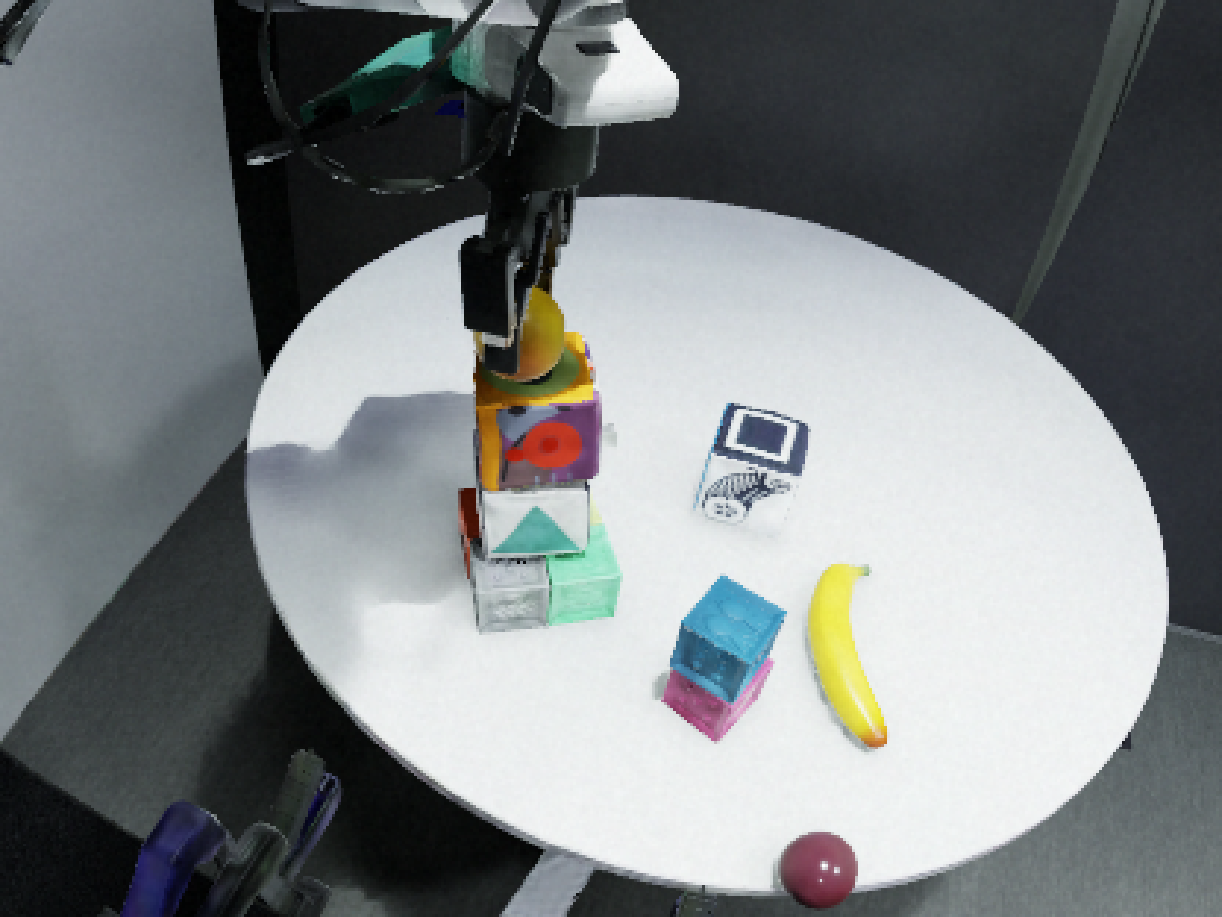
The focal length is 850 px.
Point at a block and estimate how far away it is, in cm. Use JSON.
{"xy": [738, 454], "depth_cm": 70.2}
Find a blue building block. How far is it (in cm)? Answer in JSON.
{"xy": [727, 659], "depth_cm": 52.9}
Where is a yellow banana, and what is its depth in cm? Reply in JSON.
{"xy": [821, 624], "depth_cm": 63.3}
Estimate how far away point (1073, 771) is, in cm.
56.8
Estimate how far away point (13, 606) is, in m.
1.169
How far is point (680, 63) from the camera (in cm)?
126.6
